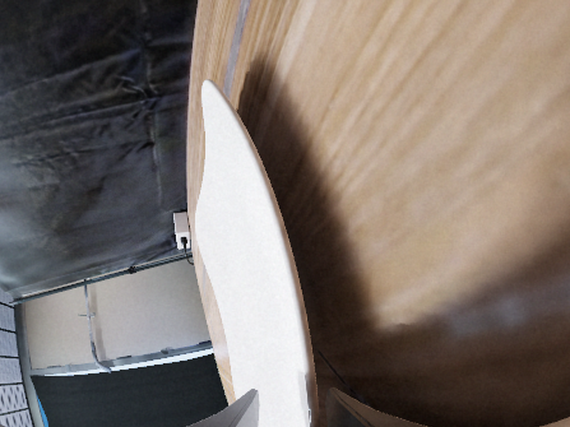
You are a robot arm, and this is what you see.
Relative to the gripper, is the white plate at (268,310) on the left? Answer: Yes
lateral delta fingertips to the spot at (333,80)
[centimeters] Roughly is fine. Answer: The arm's lateral step to align the jaws with the spot at (333,80) is 1 cm right.
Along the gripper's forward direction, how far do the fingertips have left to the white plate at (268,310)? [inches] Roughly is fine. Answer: In the pointing direction, the distance still to close between the jaws and the white plate at (268,310) is 2 in.
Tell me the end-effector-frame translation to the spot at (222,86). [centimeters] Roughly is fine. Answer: Measured from the fingertips in the gripper's own frame, the spot at (222,86) lies 5 cm left, 13 cm up and 17 cm forward.
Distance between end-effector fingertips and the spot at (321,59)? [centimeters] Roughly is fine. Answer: The spot at (321,59) lies roughly 12 cm from the fingertips.
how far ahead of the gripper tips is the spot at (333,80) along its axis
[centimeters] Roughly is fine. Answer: The remaining forward travel before the fingers are even with the spot at (333,80) is 2 cm.
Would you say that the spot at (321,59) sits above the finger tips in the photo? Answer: Yes.
